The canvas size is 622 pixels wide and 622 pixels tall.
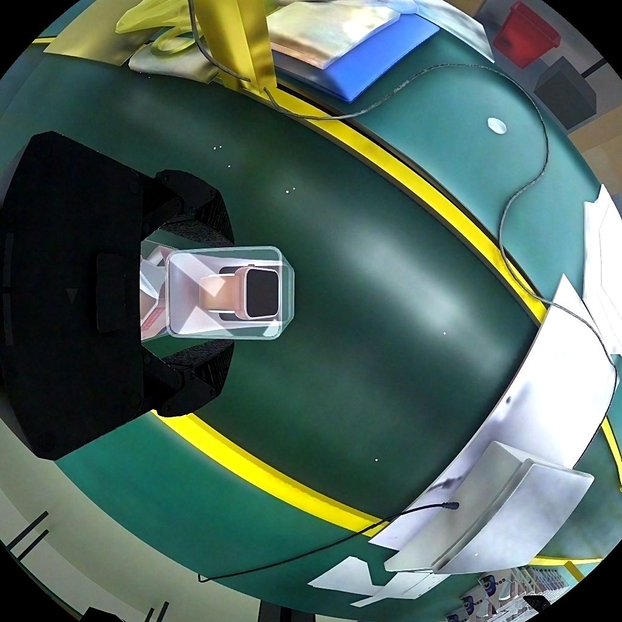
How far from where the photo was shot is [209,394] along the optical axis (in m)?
0.141

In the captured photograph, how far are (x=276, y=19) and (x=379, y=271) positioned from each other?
0.440 metres

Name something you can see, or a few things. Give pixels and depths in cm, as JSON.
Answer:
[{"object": "weighing scale", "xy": [522, 512], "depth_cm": 21.4}, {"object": "dark grey cord", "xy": [294, 115], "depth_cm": 27.4}]

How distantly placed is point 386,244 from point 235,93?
0.311 metres

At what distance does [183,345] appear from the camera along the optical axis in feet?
1.029

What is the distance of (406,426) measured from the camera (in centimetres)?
32.4

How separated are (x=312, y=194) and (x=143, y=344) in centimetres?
29.7

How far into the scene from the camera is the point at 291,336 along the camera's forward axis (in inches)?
12.36

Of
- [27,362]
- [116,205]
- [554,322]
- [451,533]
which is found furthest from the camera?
[554,322]

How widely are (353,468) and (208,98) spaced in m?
0.581

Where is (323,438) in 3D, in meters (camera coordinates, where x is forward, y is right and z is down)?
(0.324, 0.016, 0.168)

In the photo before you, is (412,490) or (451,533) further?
(412,490)

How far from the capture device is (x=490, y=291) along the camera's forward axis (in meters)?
0.313

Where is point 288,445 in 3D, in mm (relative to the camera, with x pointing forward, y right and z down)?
(324, -30, 179)

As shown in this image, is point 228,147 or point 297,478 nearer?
point 228,147

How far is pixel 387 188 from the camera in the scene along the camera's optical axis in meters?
0.302

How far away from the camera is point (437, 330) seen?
1.035 ft

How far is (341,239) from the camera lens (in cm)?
30.7
